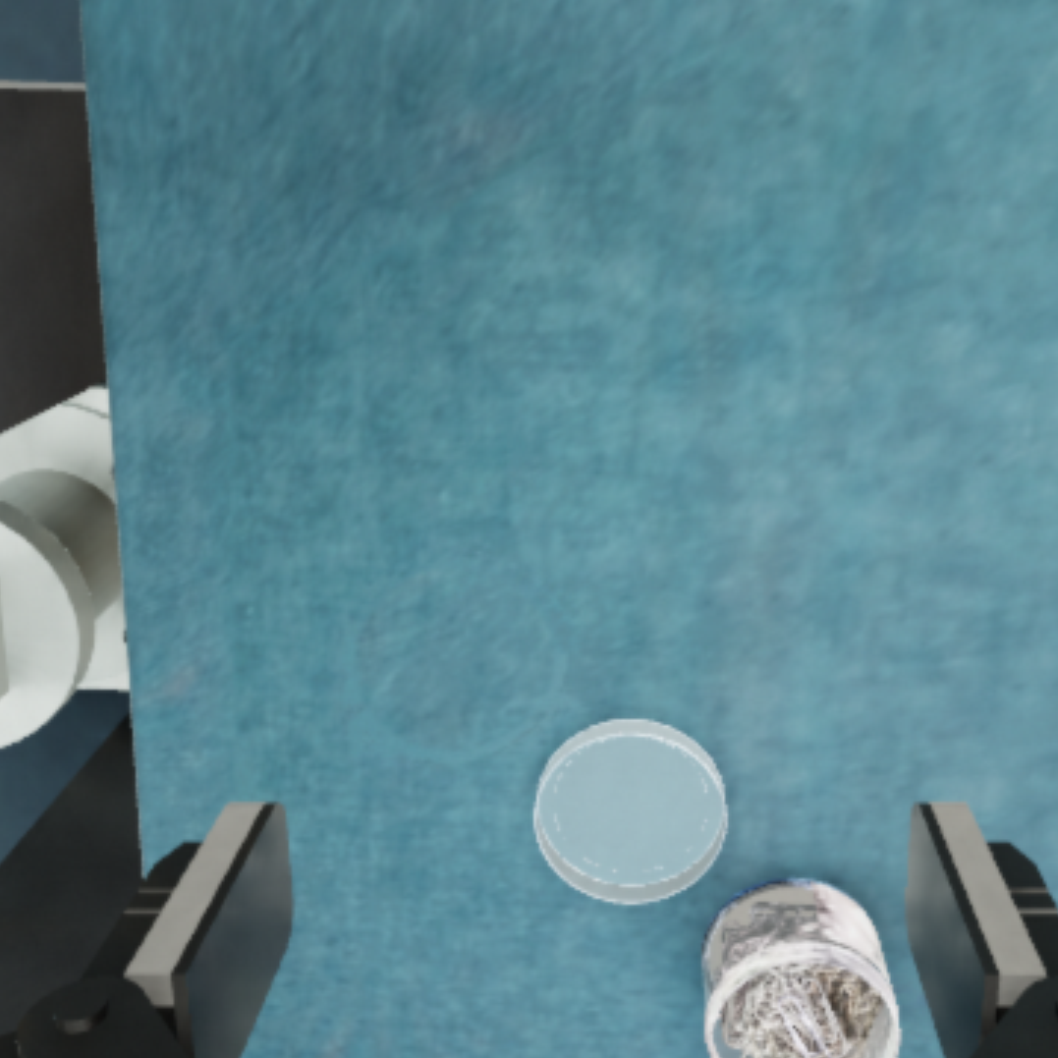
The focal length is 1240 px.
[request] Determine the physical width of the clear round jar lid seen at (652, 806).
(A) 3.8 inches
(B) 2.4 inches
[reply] (B) 2.4 inches
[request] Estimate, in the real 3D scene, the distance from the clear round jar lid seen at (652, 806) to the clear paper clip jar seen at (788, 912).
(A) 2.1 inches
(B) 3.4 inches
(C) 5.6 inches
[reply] (A) 2.1 inches
